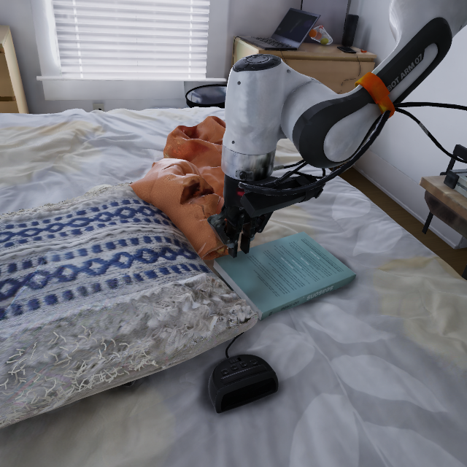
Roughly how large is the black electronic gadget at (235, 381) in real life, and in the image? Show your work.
Physical size ~ 9.7 cm
Edge pixels: (208, 390), (272, 369)
Apparent size = sqrt((272 - 208)**2 + (390 - 369)**2) = 67 px
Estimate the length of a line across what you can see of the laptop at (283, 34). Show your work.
Physical size ~ 39.6 cm
Edge pixels: (261, 48), (317, 14)
Apparent size = sqrt((317 - 261)**2 + (48 - 14)**2) = 66 px
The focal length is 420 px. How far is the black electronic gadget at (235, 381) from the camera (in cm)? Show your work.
Depth = focal length * physical size / apparent size = 420 * 9.7 / 67 = 60.8 cm
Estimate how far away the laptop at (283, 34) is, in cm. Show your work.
Depth = focal length * physical size / apparent size = 420 * 39.6 / 66 = 252.0 cm
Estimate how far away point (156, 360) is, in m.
0.57
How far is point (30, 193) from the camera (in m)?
1.03
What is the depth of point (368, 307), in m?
0.77
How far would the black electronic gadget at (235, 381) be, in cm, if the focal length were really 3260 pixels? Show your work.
Depth = focal length * physical size / apparent size = 3260 * 9.7 / 67 = 472.0 cm
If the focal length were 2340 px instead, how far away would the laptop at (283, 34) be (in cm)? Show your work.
Depth = focal length * physical size / apparent size = 2340 * 39.6 / 66 = 1404.0 cm
